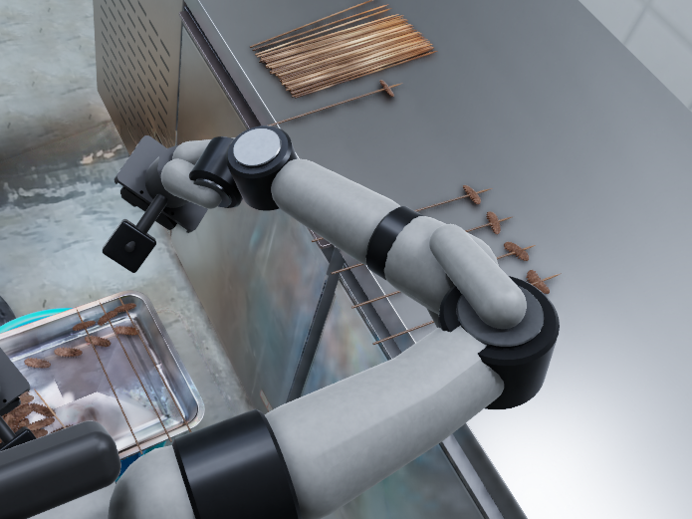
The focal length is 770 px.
Tell me the distance from the viewpoint to pixel (456, 272). Answer: about 57.9 cm
For this image, determine the depth of pixel (550, 303). Answer: about 57.5 cm
Which has the larger distance to the camera, pixel (664, 265) or pixel (433, 41)? Answer: pixel (433, 41)
How far apart, point to point, are pixel (456, 272) and pixel (433, 41)? Answer: about 84.4 cm
What's the camera depth reading for pixel (616, 222)? Answer: about 114.4 cm
How far is pixel (505, 235) from me, looking through this camera? Answer: about 107.8 cm
So is pixel (529, 193) further from the camera than 200 cm, would you say? Write 1 for yes and 0 for no. Answer: 0
